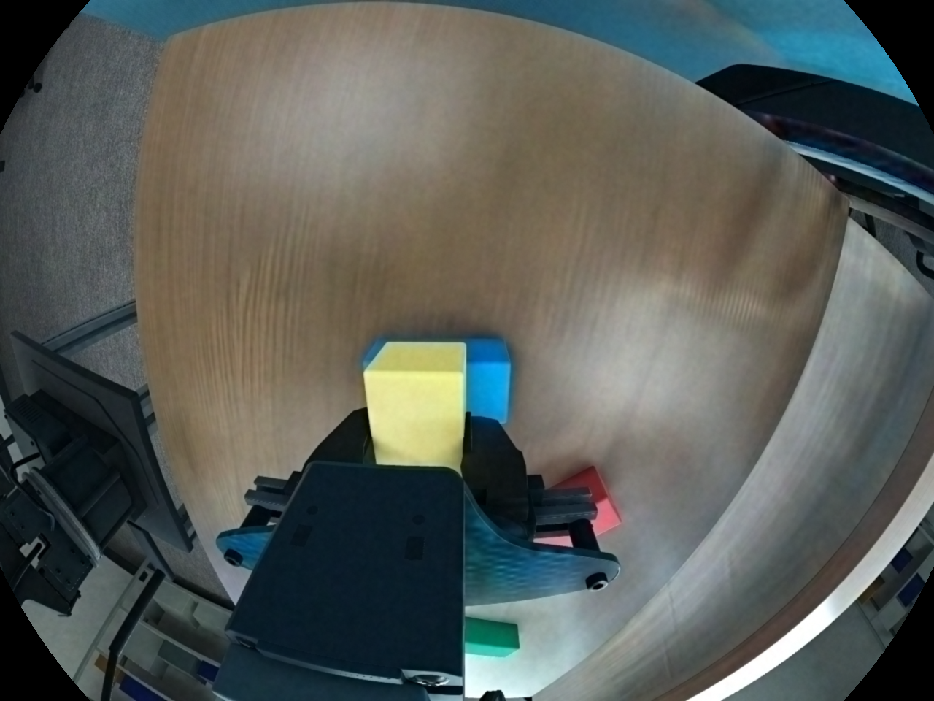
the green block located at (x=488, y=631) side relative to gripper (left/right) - right
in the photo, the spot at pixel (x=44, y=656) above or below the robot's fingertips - below
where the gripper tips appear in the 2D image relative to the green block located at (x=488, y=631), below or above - above
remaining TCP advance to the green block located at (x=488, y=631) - 0.04 metres
